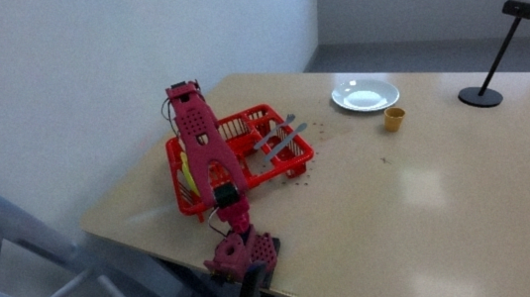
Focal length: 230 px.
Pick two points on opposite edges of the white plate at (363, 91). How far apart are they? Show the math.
Real span ~ 19.6 cm
Edge pixels: (332, 95), (399, 95)
Apparent span = 399 - 332 = 67 px
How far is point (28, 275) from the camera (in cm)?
53.2
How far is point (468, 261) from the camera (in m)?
0.36
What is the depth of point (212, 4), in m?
1.01
